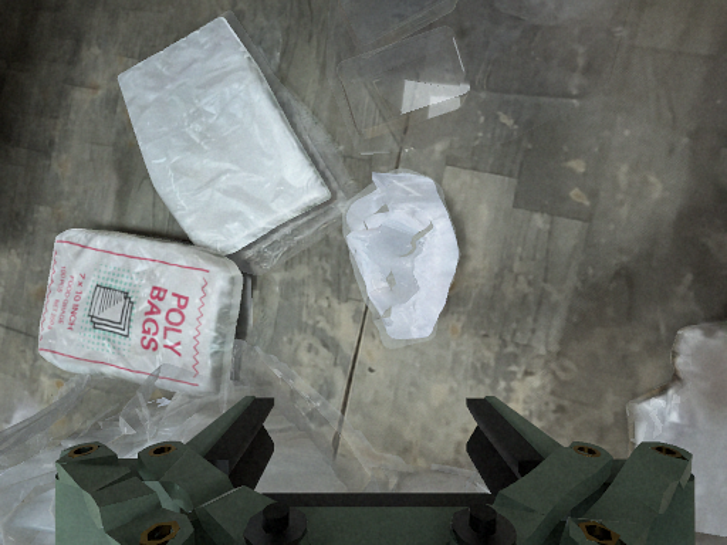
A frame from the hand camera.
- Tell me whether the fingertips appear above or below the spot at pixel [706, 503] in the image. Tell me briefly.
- In the image, the fingertips are above the spot at pixel [706, 503].
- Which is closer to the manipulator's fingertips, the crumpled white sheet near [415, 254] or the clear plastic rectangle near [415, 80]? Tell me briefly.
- Closest is the crumpled white sheet.
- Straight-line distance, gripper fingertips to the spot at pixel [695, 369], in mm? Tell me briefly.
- 370 mm from the fingertips.
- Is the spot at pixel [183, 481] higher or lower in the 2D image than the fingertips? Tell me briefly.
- The spot at pixel [183, 481] is lower in the 2D image.
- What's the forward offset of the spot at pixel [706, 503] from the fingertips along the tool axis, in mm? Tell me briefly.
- Looks like 191 mm.
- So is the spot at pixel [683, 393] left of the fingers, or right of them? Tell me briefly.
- Right.
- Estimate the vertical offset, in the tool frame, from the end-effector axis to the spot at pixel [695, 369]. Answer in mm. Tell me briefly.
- You'd move 31 mm down.
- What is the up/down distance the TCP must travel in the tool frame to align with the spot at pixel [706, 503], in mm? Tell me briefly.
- It's 159 mm down.
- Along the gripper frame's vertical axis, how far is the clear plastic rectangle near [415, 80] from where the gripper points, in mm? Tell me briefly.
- The gripper should go 257 mm up.
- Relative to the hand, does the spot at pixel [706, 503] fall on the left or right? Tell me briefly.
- Should be right.
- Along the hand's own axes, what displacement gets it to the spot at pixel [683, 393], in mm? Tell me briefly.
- It's 309 mm right, 56 mm down and 196 mm forward.
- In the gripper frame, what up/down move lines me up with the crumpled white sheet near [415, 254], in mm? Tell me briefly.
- Go 77 mm up.
